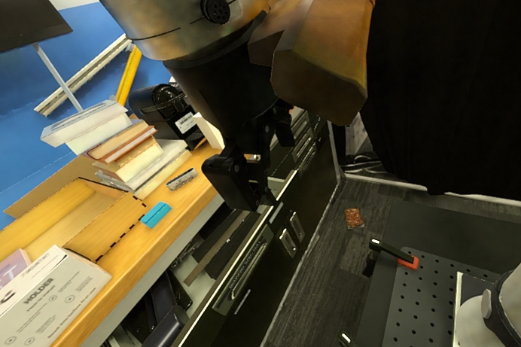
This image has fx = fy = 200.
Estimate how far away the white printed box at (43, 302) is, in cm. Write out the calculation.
Actual span ≈ 12.4 cm
Opposite edges: (15, 277), (68, 325)
Span in the image = sqrt((68 - 15)^2 + (325 - 277)^2) = 72 px
Distance = focal length * actual span / span in the image = 200 * 12.4 / 72 = 34.4 cm
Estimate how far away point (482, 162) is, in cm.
109.0
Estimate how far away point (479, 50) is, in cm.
81.6
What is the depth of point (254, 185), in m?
0.192
